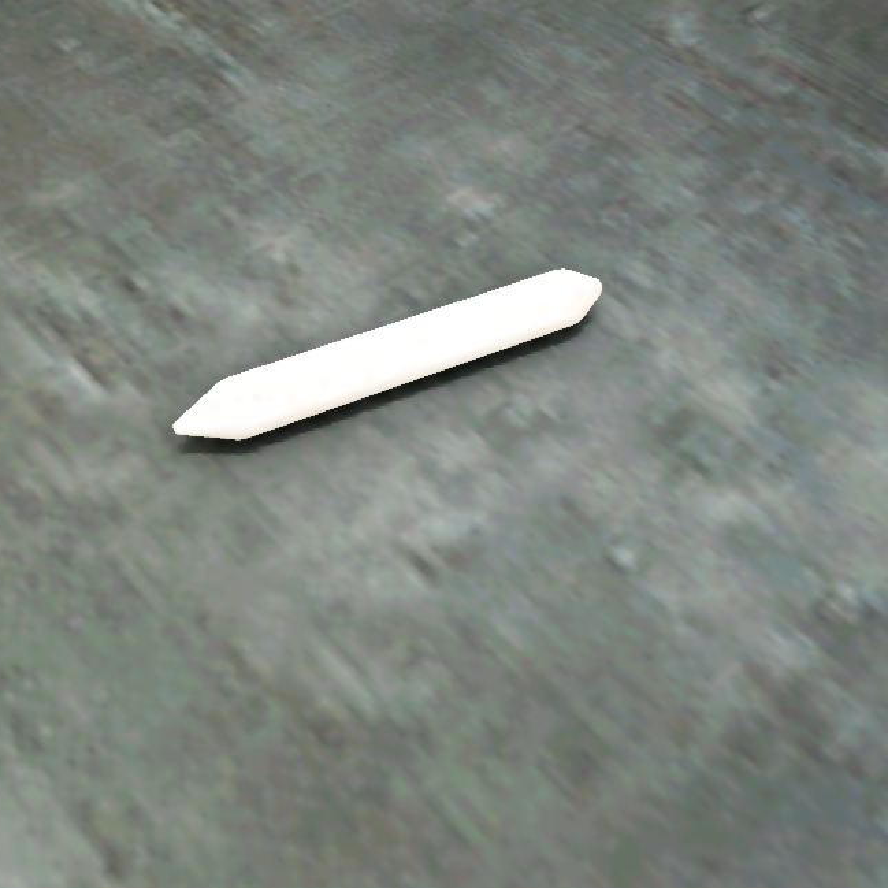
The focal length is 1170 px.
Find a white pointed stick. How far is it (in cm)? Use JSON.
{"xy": [218, 412], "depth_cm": 22.1}
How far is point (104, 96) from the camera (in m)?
0.291
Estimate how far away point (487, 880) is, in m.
0.182
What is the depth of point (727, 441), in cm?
23.7
